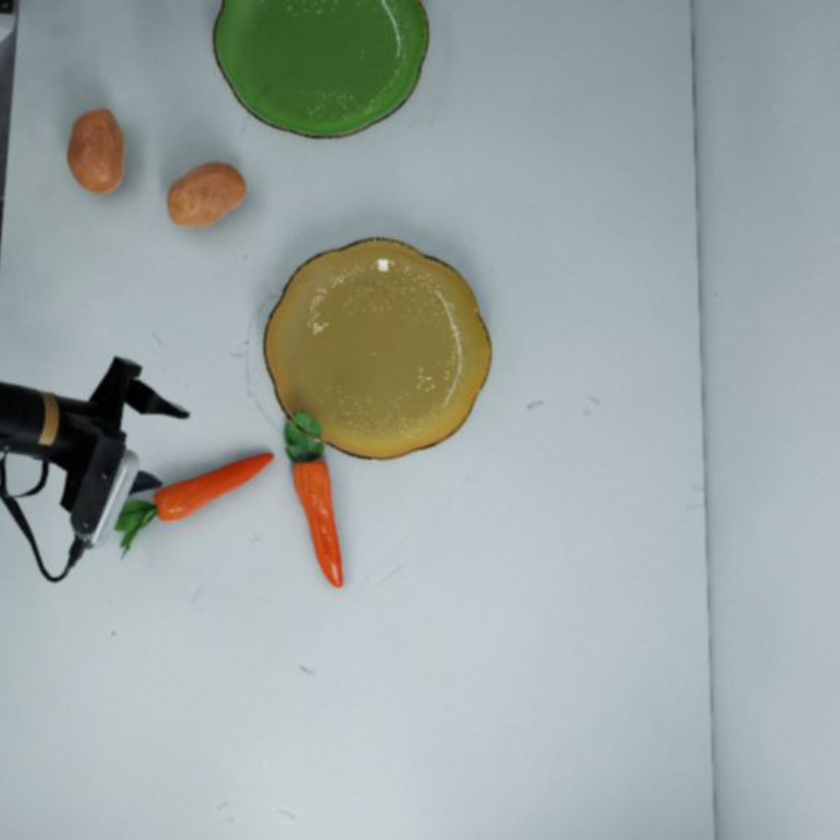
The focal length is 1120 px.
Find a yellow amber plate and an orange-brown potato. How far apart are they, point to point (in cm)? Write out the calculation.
Yellow amber plate: at (419, 346), depth ≈ 126.4 cm
Orange-brown potato: at (207, 201), depth ≈ 123.2 cm
Difference across the image ≈ 28.3 cm
Depth difference = 126.4 - 123.2 = 3.2 cm
Distance = √(difference across the image² + depth difference²) = √(28.3² + 3.2²) = 28.5 cm
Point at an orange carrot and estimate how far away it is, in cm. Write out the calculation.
Pixel: (302, 449)
Edge pixels: (301, 431), (329, 581)
Span in pixels = √((329 - 301)² + (581 - 431)²) = 153 px
True span ≈ 16.5 cm
Depth = focal length × true span / span in pixels = 1120 × 16.5 / 153 = 120.8 cm
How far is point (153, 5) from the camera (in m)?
1.329
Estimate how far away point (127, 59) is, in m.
1.316
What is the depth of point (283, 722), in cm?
119.7
